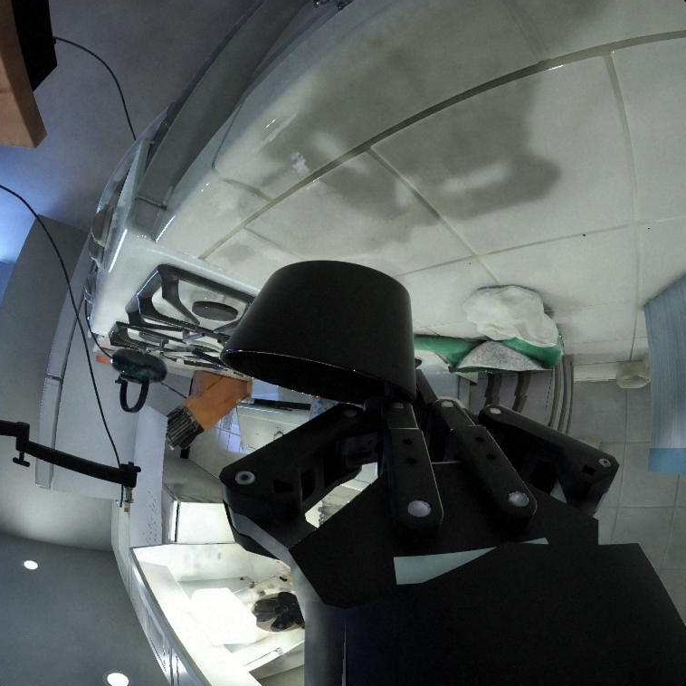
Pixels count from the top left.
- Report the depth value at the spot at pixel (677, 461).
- roughly 13.5 cm
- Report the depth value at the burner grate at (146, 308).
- roughly 37.9 cm
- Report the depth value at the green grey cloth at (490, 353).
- roughly 35.6 cm
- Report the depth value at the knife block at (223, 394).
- roughly 115.4 cm
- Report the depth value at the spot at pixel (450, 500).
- roughly 7.8 cm
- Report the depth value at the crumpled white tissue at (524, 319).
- roughly 24.5 cm
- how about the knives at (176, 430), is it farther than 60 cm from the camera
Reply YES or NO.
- YES
